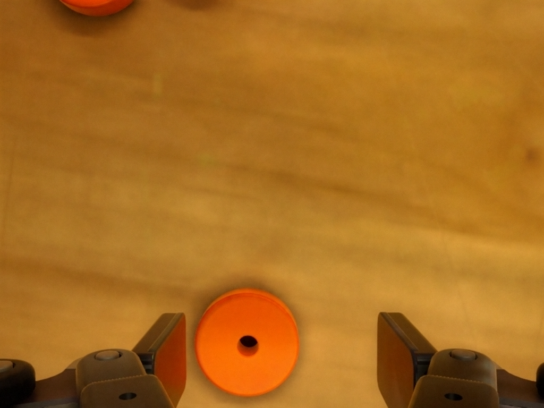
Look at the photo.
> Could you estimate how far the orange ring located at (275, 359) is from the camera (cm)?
18.1 centimetres.
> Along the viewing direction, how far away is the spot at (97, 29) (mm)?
Looks like 187 millimetres.
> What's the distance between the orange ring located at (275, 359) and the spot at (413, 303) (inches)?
Around 2.2 inches, point to point.
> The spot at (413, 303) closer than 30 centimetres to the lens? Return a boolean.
true
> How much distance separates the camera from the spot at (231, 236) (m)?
It's roughly 0.190 metres from the lens.
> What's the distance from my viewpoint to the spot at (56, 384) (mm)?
Approximately 100 millimetres.
